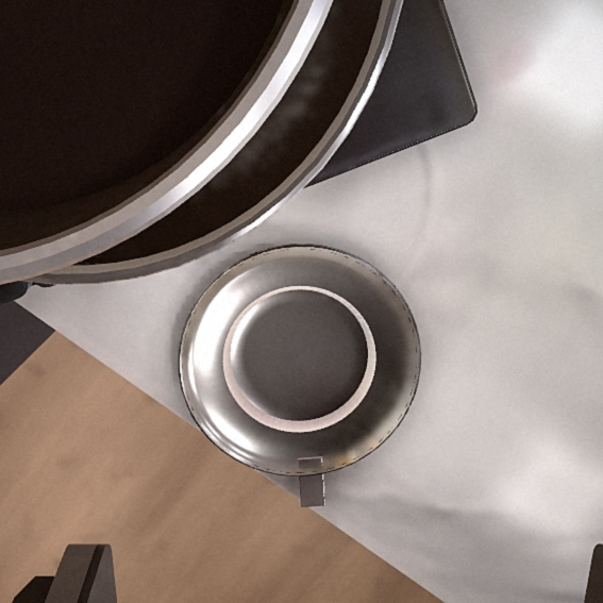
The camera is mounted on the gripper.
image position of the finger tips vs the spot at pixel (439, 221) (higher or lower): Lower
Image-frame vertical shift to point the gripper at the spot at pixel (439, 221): Up
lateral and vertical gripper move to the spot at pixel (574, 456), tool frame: 80mm to the right / 41mm down
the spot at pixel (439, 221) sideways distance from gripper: 33mm to the right
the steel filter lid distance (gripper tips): 101mm
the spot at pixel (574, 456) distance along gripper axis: 97mm
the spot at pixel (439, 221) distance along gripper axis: 108mm
